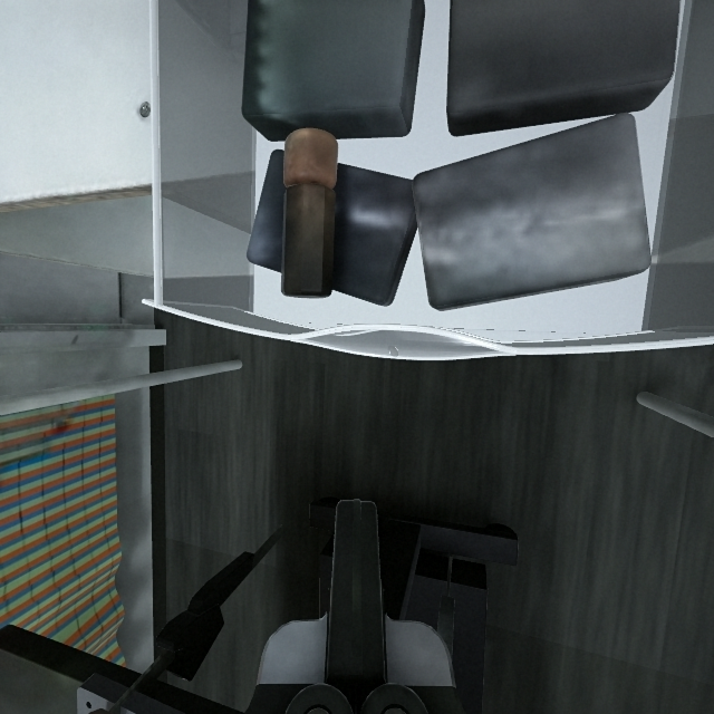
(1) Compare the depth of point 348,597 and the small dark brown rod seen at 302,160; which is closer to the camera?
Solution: point 348,597
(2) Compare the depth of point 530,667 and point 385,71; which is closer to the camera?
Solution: point 385,71
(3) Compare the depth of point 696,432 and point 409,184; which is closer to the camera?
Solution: point 409,184
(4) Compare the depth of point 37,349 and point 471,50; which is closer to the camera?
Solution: point 471,50
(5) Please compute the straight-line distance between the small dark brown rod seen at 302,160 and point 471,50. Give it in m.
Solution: about 0.057 metres
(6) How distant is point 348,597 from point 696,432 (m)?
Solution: about 1.075 metres
